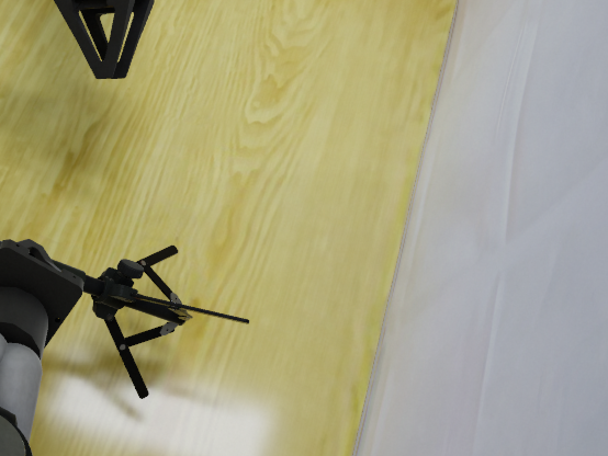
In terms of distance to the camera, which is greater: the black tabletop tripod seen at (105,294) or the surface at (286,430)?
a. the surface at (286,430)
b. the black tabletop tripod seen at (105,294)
a

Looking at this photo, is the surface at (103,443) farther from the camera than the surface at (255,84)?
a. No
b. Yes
a

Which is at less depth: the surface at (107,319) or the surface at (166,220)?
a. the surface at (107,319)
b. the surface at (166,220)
a

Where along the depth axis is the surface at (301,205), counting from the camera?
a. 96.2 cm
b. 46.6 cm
a

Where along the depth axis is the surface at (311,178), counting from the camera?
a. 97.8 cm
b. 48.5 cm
a

